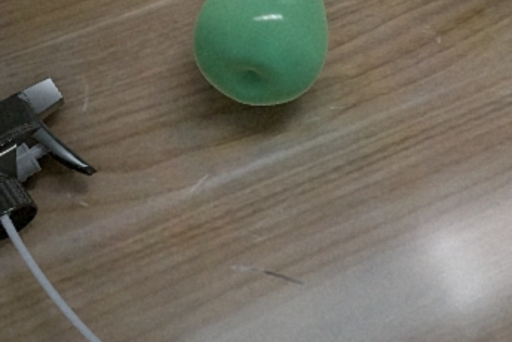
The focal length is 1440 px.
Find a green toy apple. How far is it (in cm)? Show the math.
Location: (273, 20)
Opposite edges: (194, 29), (327, 29)
Size in pixels = 327 − 194 = 133 px
True size ≈ 6.7 cm
Depth = focal length × true size / size in pixels = 1440 × 6.7 / 133 = 72.5 cm
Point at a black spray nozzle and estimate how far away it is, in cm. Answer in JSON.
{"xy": [25, 142], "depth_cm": 73.0}
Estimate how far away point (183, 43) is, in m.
0.778
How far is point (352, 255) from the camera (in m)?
0.737
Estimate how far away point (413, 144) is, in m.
0.760
